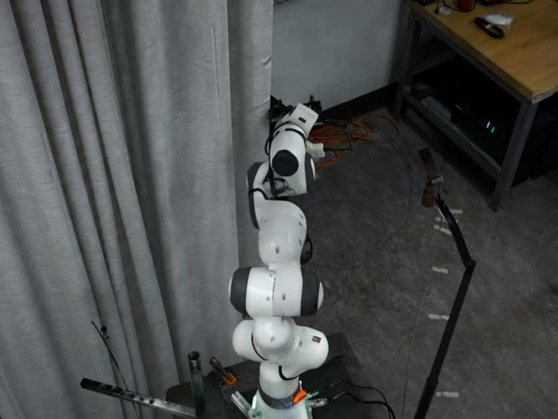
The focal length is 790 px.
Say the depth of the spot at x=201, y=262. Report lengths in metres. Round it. 2.6 m.
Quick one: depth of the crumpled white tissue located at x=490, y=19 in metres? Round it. 3.8 m.
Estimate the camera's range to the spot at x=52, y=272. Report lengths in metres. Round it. 2.2 m.
